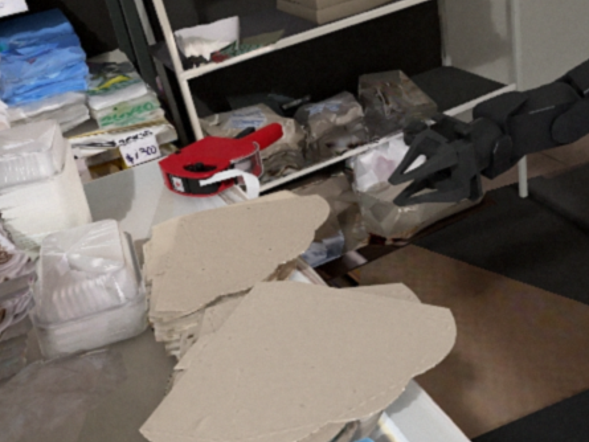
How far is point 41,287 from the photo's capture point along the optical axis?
2.459 feet

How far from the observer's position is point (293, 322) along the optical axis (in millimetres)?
607

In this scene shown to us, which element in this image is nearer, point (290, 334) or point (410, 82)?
point (290, 334)

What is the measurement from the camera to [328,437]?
487 mm

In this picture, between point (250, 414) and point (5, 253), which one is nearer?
point (250, 414)

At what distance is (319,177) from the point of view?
201.6 centimetres

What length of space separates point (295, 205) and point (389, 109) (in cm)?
110.0

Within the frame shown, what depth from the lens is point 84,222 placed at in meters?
0.950

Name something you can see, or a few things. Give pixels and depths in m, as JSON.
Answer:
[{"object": "red pricing gun", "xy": [189, 158], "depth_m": 1.086}]

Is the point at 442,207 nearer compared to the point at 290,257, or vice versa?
the point at 290,257

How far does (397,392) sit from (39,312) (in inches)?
18.46

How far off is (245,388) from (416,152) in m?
0.378

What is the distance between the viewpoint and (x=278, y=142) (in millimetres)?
1758

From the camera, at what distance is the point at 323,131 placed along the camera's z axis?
70.21 inches

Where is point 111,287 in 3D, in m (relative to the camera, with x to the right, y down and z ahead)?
(-0.218, 0.080, 0.751)

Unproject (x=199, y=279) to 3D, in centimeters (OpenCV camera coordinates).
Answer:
(-11.7, 7.3, 77.7)

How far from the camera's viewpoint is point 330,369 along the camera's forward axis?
54.6cm

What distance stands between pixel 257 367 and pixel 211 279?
0.230m
